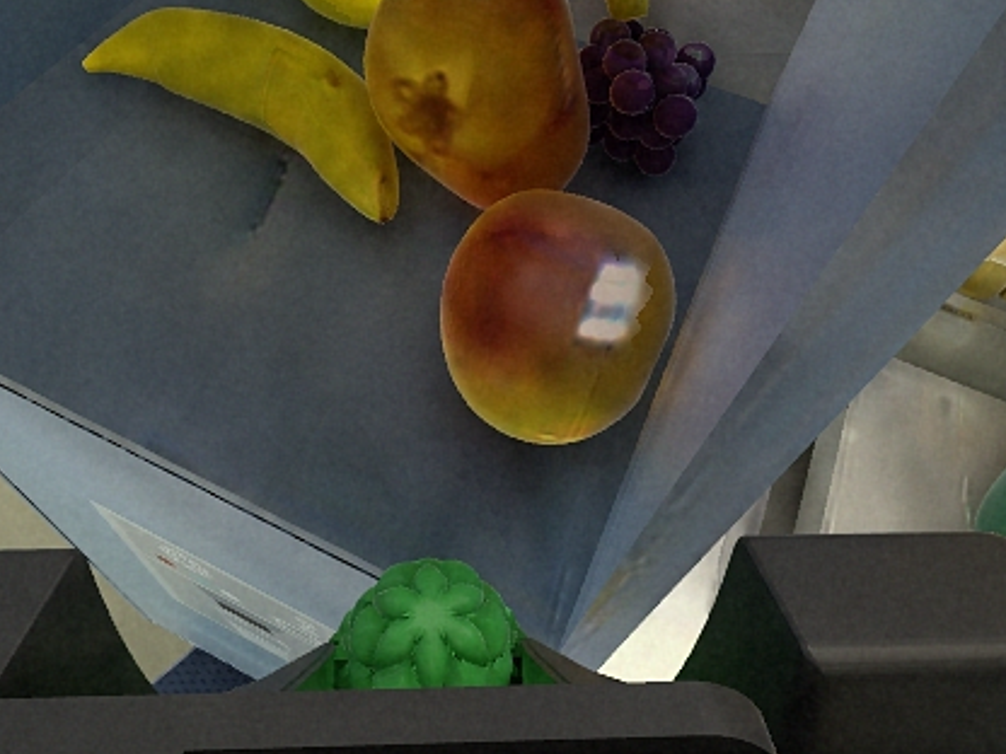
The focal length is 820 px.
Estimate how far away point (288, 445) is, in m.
0.238
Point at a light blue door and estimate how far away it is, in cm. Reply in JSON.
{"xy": [206, 564], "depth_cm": 32.9}
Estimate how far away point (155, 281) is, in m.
0.268
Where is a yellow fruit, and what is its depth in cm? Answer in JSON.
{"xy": [177, 47], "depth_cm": 29.1}
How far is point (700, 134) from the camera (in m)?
0.327
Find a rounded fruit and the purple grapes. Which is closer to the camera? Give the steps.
Rounded fruit: at (494, 64), depth ≈ 23.7 cm
Purple grapes: at (654, 97), depth ≈ 28.7 cm
Depths: 23.7 < 28.7
Closer: rounded fruit
